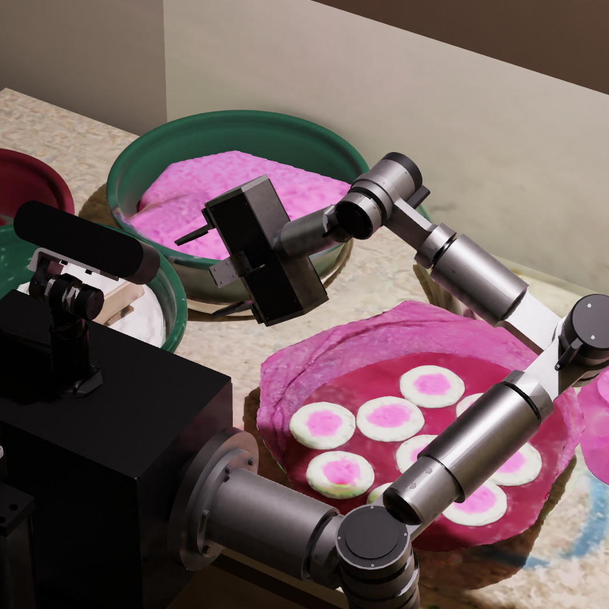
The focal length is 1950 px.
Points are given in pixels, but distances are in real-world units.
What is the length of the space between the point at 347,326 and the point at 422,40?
16.86 inches

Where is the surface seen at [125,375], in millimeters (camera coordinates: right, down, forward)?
(-189, 75, 2061)

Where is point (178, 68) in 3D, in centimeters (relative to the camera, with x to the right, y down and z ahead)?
(-19.4, -36.4, 301.4)

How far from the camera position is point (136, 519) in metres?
1.979

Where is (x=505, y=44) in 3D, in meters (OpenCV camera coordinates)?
(0.274, -0.356, 2.666)

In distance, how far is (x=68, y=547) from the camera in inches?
81.48

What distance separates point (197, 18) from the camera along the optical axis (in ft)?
9.630

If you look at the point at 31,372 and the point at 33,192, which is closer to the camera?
the point at 31,372

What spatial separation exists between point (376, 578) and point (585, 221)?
993mm

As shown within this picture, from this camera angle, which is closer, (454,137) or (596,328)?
(596,328)

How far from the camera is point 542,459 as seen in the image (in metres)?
2.431

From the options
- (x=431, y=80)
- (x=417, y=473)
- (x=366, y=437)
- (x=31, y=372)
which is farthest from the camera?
(x=431, y=80)

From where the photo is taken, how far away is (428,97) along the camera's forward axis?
9.144 feet

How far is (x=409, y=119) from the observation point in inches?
111.37

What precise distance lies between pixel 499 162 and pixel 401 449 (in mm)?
544

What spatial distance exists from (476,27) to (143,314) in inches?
23.76

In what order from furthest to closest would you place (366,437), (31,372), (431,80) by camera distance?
(431,80) → (366,437) → (31,372)

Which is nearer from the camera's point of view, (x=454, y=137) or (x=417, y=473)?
(x=417, y=473)

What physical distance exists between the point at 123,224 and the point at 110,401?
2.354 ft

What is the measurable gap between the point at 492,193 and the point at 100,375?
0.941m

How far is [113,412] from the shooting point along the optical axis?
6.614 ft

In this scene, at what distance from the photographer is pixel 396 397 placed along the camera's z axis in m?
2.513

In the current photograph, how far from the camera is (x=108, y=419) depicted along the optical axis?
200.8 cm
